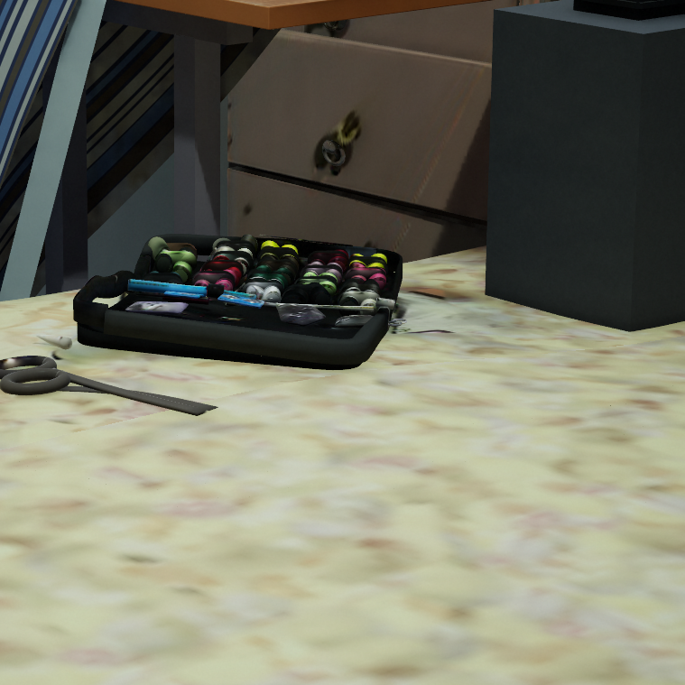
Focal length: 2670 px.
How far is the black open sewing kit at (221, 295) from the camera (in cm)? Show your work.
Actual size: about 21.3 cm
Edges: (85, 283), (392, 311)
Size in pixels = sqrt((392 - 85)^2 + (311 - 283)^2) = 308 px
Distance from the camera = focal length * actual size / size in pixels = 2670 * 21.3 / 308 = 184.6 cm
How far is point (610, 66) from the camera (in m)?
1.81
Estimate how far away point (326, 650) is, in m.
1.19
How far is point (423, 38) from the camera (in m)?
2.86
